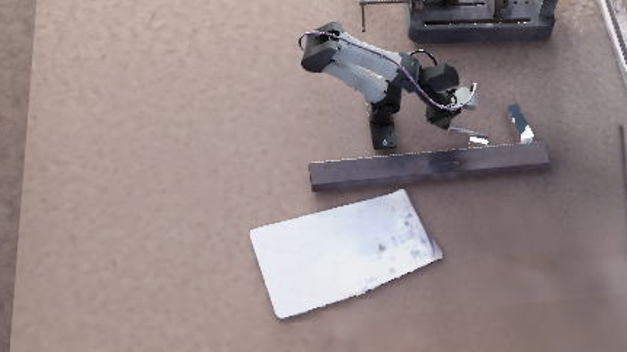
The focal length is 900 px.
How long is the white sheet at (338, 264) physically? Reply in plain English. 0.45 m.
Say how far the dark steel beam at (435, 168) is from the white sheet at (338, 264). Reply in plain English. roughly 0.39 m
